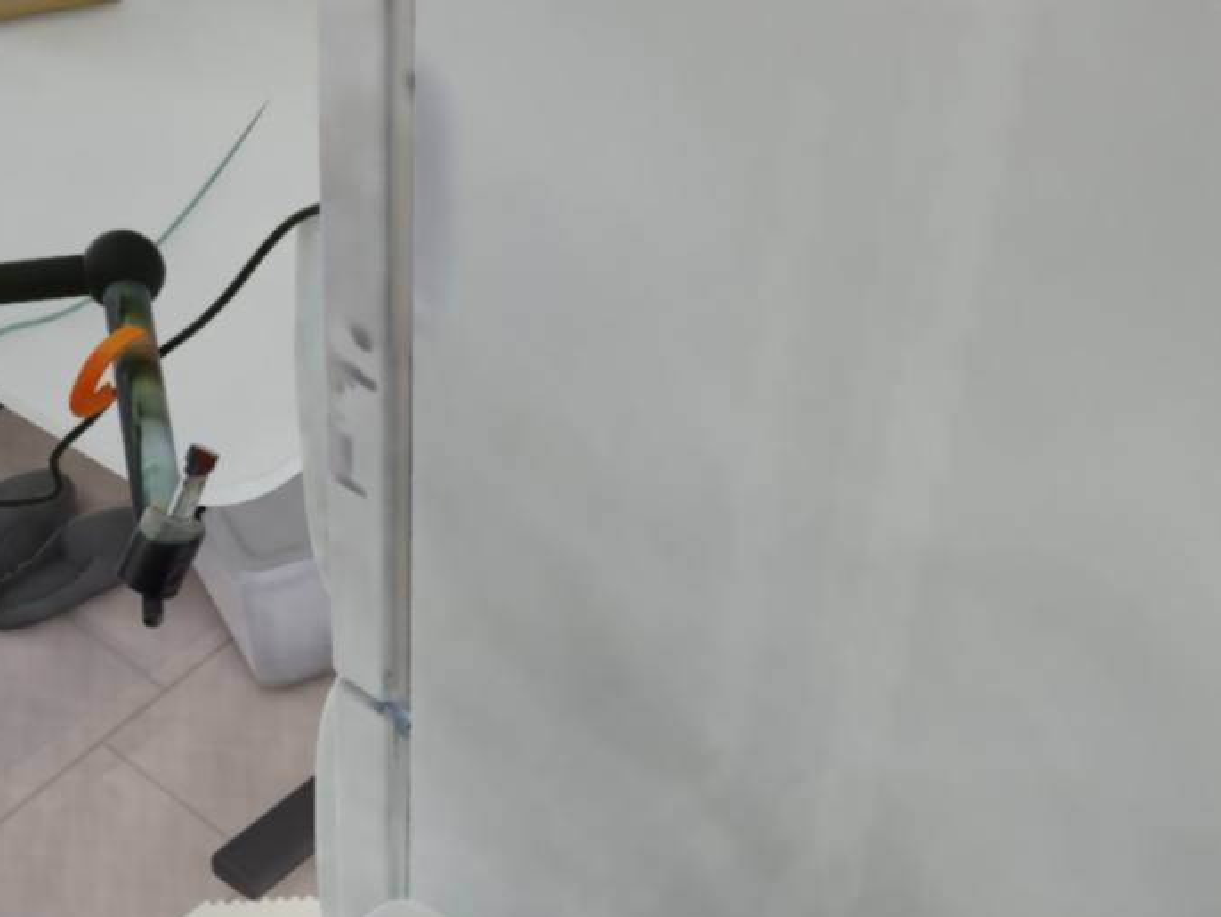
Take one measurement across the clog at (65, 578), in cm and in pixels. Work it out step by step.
Actual size ≈ 10.0 cm
Edge pixels: (47, 541), (78, 605)
Size in pixels = √((78 − 47)² + (605 − 541)²) = 71 px
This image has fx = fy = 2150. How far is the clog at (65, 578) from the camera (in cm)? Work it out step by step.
Distance from the camera = focal length × actual size / size in pixels = 2150 × 10.0 / 71 = 302.8 cm
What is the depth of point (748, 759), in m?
1.17
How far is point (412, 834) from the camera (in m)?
1.44
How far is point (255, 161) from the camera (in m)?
2.32
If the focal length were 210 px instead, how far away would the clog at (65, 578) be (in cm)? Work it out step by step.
Distance from the camera = focal length × actual size / size in pixels = 210 × 10.0 / 71 = 29.6 cm
